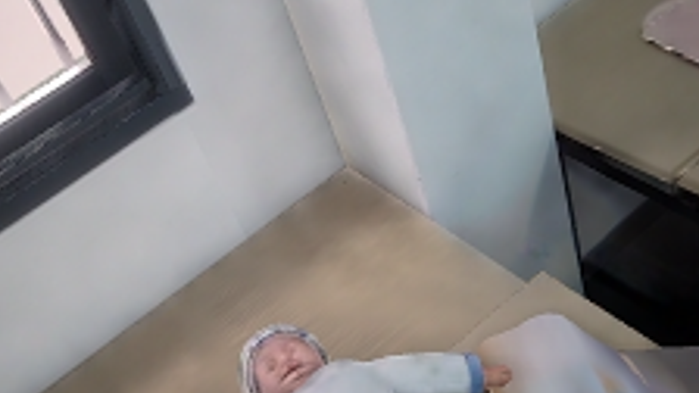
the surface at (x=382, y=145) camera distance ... 133 centimetres.
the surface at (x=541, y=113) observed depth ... 141 centimetres.
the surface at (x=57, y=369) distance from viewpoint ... 133 centimetres.
